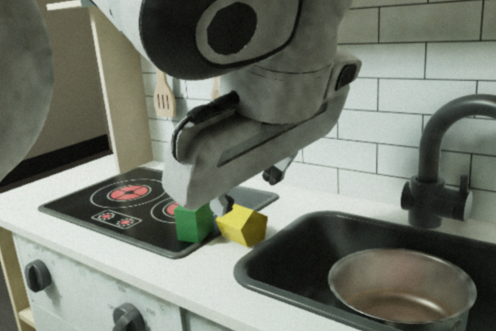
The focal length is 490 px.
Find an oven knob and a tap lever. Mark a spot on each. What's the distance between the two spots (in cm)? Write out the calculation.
Oven knob: pixel (126, 316), depth ~ 49.8 cm
Tap lever: pixel (460, 199), depth ~ 47.7 cm
Offset in the image plane ~ 35.0 cm
Depth offset = 49.8 - 47.7 = 2.1 cm
Distance = sqrt(offset in the image plane**2 + depth offset**2) = sqrt(35.0**2 + 2.1**2) = 35.1 cm
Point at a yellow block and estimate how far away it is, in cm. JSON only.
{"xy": [249, 233], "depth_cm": 50.1}
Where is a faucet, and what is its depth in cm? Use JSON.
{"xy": [491, 107], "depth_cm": 41.7}
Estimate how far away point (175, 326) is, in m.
0.46
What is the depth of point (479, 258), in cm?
45.6
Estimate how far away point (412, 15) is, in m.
0.49
